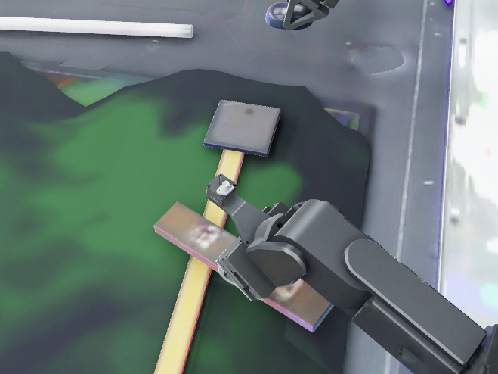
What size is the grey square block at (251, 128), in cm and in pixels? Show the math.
Actual span: about 10.1 cm
Endpoints: (211, 121), (275, 133)
Apparent span = sqrt((275 - 211)^2 + (133 - 121)^2) = 65 px
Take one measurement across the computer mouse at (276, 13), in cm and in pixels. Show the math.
Actual span: about 4.4 cm
Endpoints: (275, 27), (277, 2)
Apparent span = sqrt((277 - 275)^2 + (27 - 2)^2) = 25 px
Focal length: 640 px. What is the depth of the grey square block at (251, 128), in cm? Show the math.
Depth = focal length * actual span / apparent span = 640 * 10.1 / 65 = 99.4 cm
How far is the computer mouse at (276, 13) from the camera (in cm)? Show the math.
Depth = focal length * actual span / apparent span = 640 * 4.4 / 25 = 112.6 cm
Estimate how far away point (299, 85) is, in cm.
106.5
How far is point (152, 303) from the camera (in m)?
0.841
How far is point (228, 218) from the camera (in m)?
0.915
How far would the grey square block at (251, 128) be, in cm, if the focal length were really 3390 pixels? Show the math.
Depth = focal length * actual span / apparent span = 3390 * 10.1 / 65 = 526.8 cm
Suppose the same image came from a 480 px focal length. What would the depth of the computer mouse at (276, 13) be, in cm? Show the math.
Depth = focal length * actual span / apparent span = 480 * 4.4 / 25 = 84.5 cm
